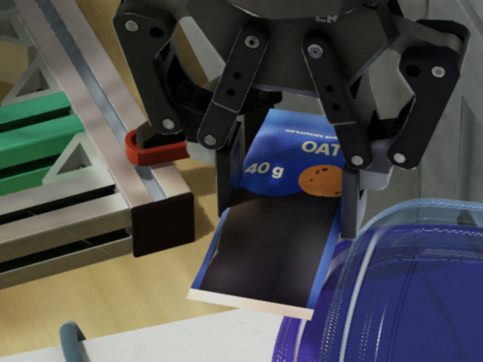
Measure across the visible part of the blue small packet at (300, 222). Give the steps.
True size ≈ 4.7 cm
Edges: (234, 199), (338, 236)
Size in pixels = √((338 − 234)² + (236 − 199)²) = 110 px
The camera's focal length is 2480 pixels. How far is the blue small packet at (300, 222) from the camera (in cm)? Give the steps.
Depth = focal length × true size / size in pixels = 2480 × 4.7 / 110 = 106.0 cm
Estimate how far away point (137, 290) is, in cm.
142.2
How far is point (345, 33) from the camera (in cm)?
95.5
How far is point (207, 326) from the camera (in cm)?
112.0
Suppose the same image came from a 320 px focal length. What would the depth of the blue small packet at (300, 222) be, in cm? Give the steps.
Depth = focal length × true size / size in pixels = 320 × 4.7 / 110 = 13.7 cm
